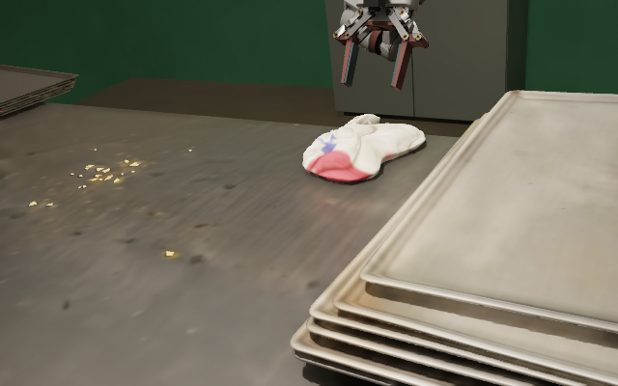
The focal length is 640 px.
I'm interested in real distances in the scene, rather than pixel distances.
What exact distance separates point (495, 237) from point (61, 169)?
0.66 m

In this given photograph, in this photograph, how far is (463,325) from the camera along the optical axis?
0.45m

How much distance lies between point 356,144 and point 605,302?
439mm

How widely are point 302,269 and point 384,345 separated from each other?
185mm

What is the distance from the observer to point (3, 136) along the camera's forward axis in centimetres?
110.0

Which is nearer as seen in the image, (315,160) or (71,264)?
(71,264)

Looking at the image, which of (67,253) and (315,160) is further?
(315,160)

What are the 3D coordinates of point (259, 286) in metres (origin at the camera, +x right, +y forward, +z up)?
(-0.047, 0.607, -0.089)

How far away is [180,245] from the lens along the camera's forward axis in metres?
0.69

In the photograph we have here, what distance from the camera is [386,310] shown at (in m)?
0.47

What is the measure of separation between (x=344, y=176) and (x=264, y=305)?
25.2 cm

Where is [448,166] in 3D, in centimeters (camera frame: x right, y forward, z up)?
(14.0, 63.9, 2.7)

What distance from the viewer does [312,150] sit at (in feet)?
2.74

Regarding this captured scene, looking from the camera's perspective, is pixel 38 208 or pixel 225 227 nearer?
pixel 225 227

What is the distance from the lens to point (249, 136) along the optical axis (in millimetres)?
968

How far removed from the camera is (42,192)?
86.5cm

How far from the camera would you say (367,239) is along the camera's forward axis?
660 mm
